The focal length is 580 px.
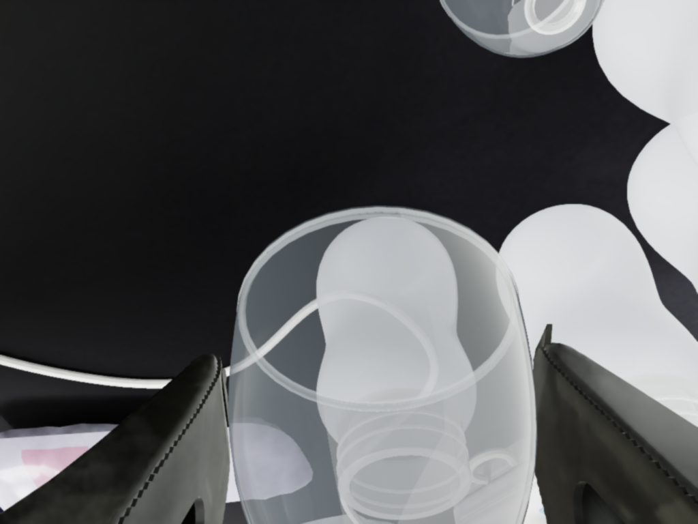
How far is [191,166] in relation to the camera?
8.31 inches

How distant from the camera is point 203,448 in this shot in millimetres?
68

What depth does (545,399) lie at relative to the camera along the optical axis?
0.08m

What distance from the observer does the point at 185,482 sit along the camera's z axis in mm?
61

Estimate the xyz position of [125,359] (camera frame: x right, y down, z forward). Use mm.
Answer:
(-105, 46, 276)

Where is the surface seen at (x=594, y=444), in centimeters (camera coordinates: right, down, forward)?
(2.7, 2.0, 6.4)

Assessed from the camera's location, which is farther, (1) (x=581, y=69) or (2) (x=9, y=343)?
(2) (x=9, y=343)

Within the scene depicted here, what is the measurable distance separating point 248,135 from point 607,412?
0.546 feet

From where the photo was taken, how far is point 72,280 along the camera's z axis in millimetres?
244

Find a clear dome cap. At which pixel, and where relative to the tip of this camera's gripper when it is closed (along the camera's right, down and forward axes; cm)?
(386,351), offset (0.0, -0.8, -2.2)

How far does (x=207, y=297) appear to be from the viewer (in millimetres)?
251

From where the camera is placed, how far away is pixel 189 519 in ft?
0.24

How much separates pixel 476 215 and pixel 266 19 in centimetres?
10.4

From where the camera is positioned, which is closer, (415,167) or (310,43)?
(310,43)

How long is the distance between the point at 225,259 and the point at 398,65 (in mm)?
104

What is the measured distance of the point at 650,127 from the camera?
20.4 cm

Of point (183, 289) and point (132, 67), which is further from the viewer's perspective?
point (183, 289)

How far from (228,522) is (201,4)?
1.037 feet

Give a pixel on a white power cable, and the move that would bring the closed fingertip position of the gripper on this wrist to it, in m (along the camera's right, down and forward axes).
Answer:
(63, 375), offset (-0.140, 0.036, 0.190)
